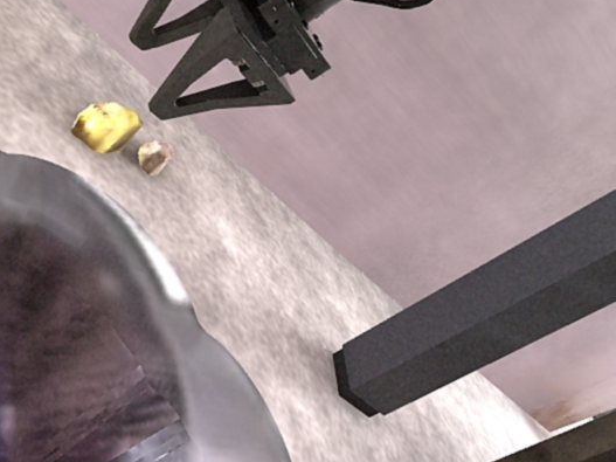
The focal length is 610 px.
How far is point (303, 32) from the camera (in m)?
0.312
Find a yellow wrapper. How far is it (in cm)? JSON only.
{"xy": [116, 123], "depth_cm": 37.1}
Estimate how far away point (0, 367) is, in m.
0.169
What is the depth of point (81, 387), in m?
0.174
